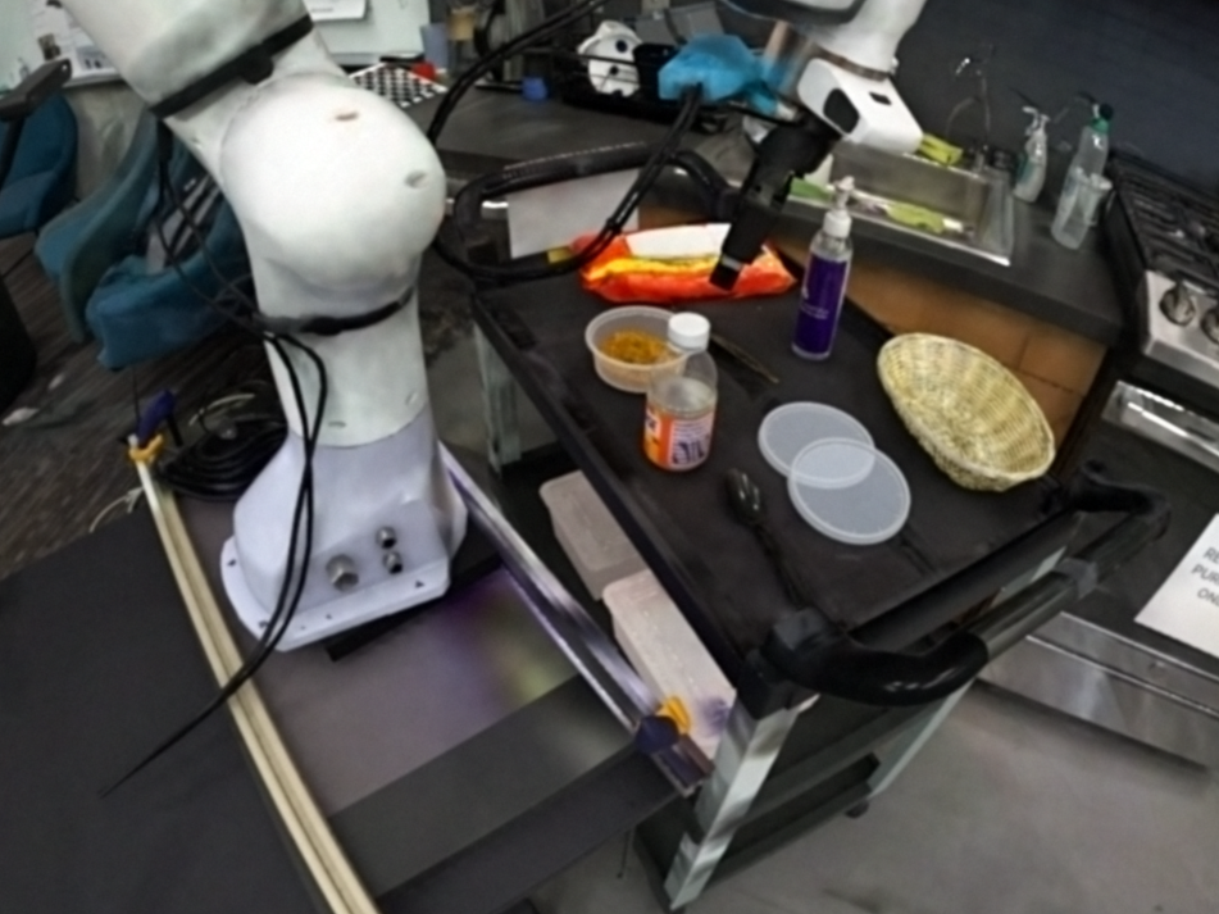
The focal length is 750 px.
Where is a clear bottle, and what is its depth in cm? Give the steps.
Pixel: (681, 404)
Edge pixels: (647, 402), (715, 409)
Size in the image = sqrt((715 - 647)^2 + (409 - 402)^2) = 68 px
True size: about 6.0 cm
Distance = focal length * true size / size in the image = 750 * 6.0 / 68 = 66.2 cm
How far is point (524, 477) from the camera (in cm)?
117.9
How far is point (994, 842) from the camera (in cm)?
116.8
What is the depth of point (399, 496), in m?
0.55
